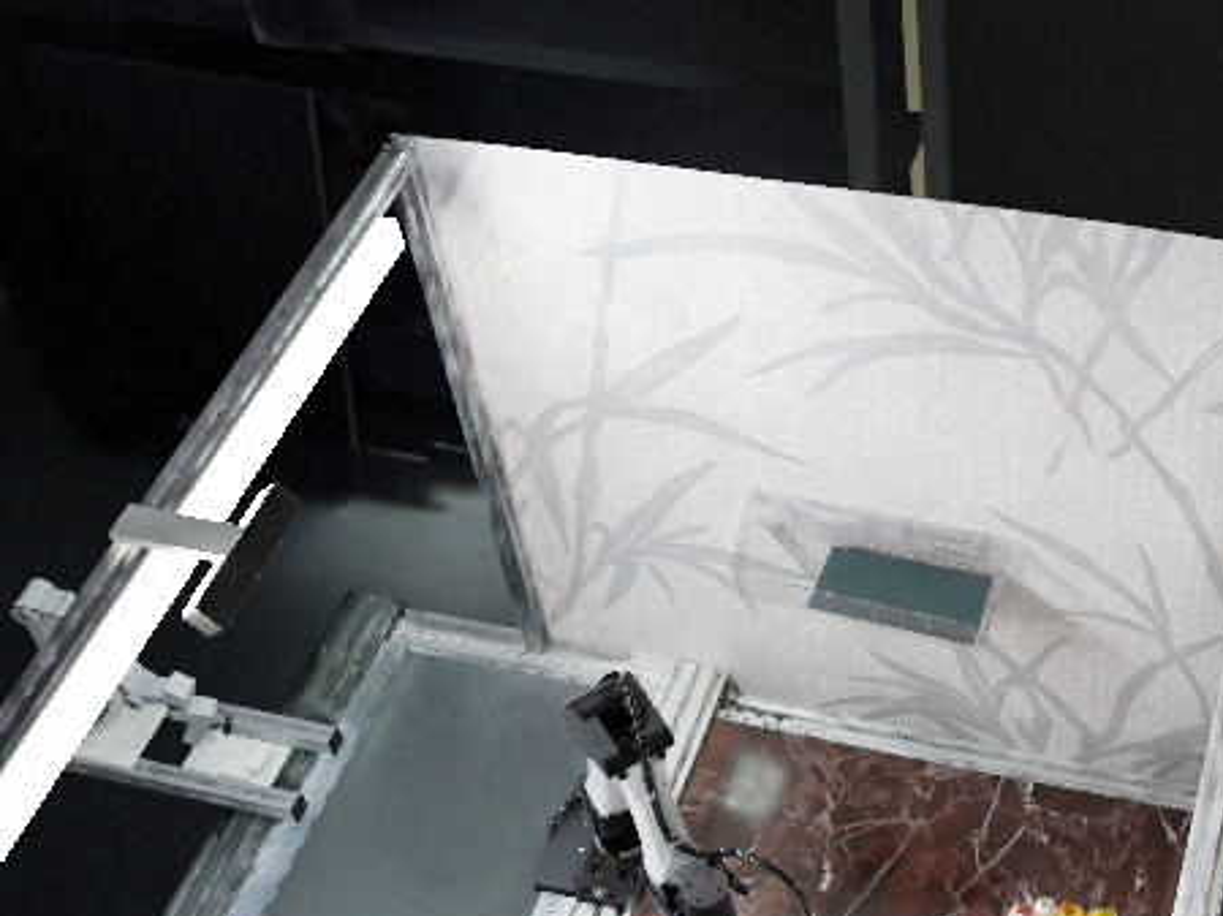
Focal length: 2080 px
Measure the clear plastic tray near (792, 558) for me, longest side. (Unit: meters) Approximately 0.35 m.
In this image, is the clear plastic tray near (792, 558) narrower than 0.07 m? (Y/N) N.
